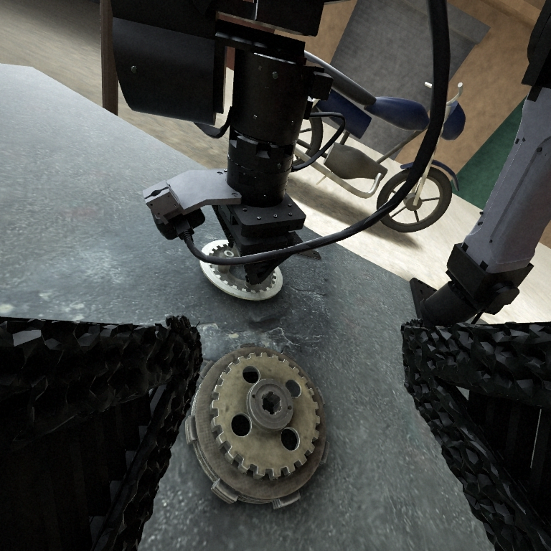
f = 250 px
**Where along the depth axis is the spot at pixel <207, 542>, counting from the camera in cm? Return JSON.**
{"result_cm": 15.3}

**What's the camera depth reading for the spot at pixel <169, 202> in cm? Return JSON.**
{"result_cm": 19.1}

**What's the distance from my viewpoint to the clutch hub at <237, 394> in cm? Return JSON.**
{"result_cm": 19.5}

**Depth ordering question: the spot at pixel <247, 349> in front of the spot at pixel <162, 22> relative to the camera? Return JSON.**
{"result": false}

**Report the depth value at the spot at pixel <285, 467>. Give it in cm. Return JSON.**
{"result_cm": 17.4}

